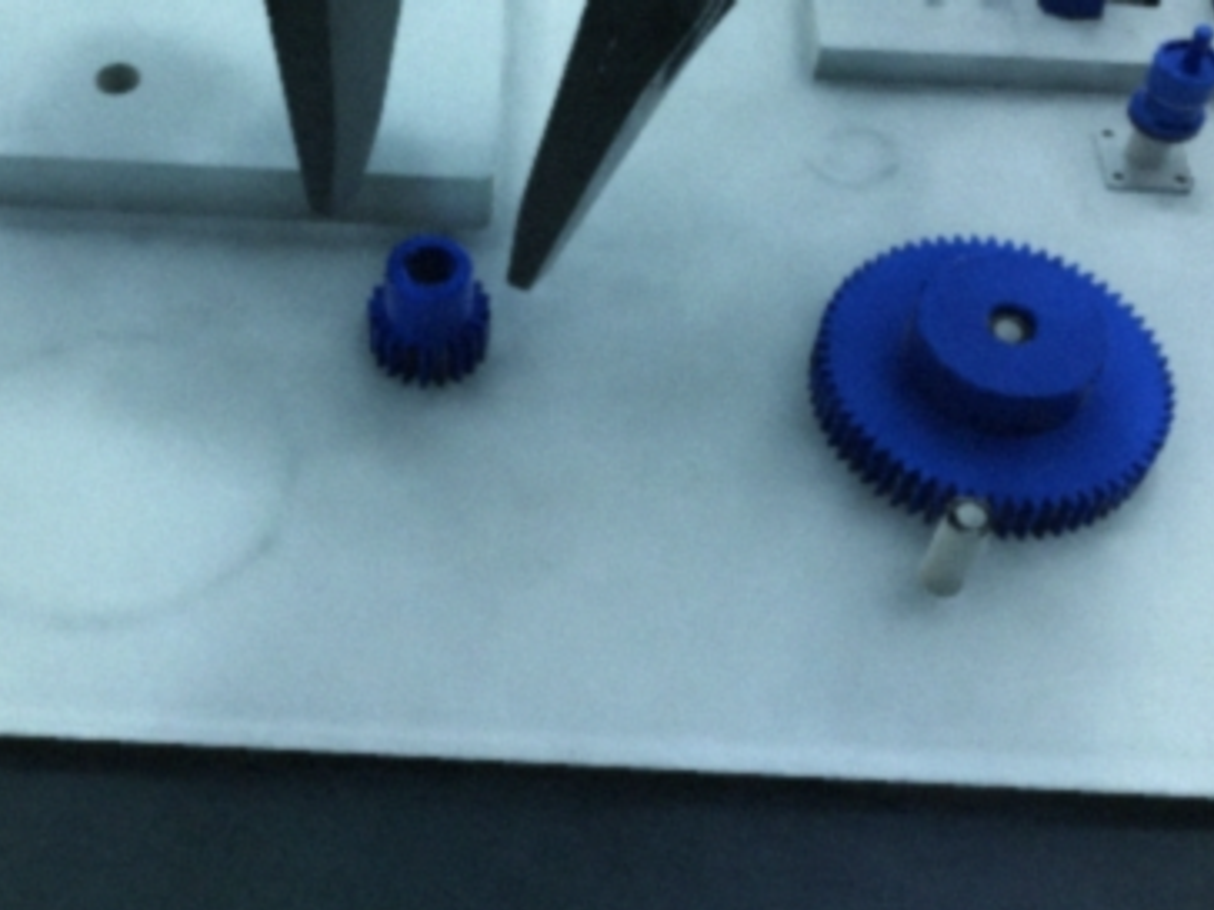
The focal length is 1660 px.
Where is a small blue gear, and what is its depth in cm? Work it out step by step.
Location: (428, 331)
Edges: (428, 237), (428, 383)
Size in the image = 383 - 237 = 146 px
Physical size ~ 2.6 cm
Depth = focal length * physical size / size in the image = 1660 * 2.6 / 146 = 29.6 cm
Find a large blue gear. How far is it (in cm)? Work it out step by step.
Location: (962, 401)
Edges: (814, 346), (1170, 427)
Size in the image = sqrt((1170 - 814)**2 + (427 - 346)**2) = 365 px
Physical size ~ 6.2 cm
Depth = focal length * physical size / size in the image = 1660 * 6.2 / 365 = 28.2 cm
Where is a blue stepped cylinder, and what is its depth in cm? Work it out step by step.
Location: (1178, 68)
Edges: (1153, 139), (1209, 27)
Size in the image = sqrt((1209 - 1153)**2 + (139 - 27)**2) = 125 px
Physical size ~ 2.3 cm
Depth = focal length * physical size / size in the image = 1660 * 2.3 / 125 = 30.5 cm
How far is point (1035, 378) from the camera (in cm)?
27.6
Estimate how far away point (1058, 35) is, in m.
0.35
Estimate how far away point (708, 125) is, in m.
0.34
